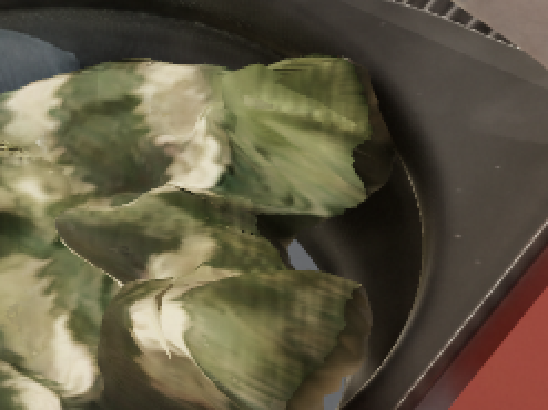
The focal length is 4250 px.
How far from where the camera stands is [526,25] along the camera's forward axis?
1.965 meters

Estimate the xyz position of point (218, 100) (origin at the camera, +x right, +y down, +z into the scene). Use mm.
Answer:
(-33, -62, 2516)

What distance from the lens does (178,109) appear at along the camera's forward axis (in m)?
2.561

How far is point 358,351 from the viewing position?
2326 millimetres

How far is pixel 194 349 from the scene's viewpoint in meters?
2.243

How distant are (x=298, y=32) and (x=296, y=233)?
5.41 inches

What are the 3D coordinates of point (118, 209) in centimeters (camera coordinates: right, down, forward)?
(-8.7, 0.2, 237.0)

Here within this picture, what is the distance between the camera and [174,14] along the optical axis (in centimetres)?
262.5

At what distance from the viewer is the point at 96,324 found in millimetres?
2428

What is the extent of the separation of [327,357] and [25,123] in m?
0.339

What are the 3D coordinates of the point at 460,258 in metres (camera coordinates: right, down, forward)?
(0.106, 0.030, 2.425)

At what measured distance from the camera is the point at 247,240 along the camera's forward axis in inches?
94.28

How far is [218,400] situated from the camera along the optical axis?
2287 millimetres

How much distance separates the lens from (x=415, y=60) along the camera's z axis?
254.1cm
